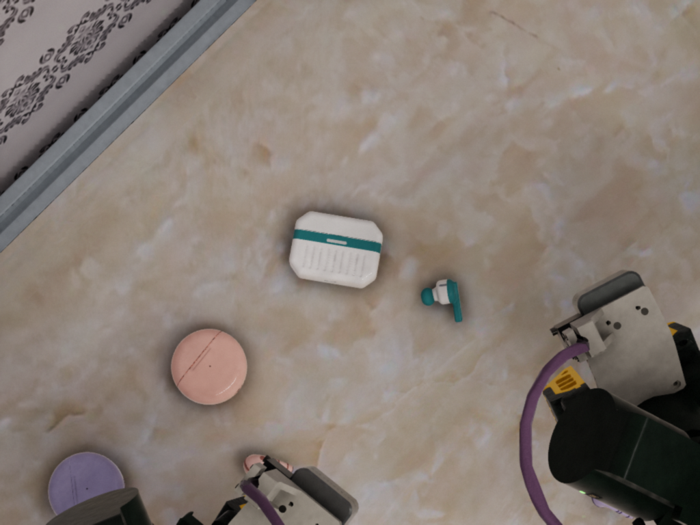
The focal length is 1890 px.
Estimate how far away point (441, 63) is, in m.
1.34
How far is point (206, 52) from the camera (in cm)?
134.3
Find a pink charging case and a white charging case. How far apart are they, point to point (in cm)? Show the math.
Pink charging case: pixel (207, 352), depth ≈ 127.8 cm
White charging case: pixel (361, 240), depth ≈ 129.2 cm
Gap across the image ≈ 12.8 cm
Depth gap = 129.2 - 127.8 = 1.4 cm
Distance = √(gap across the image² + depth gap²) = √(12.8² + 1.4²) = 12.9 cm
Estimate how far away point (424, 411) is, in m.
1.29
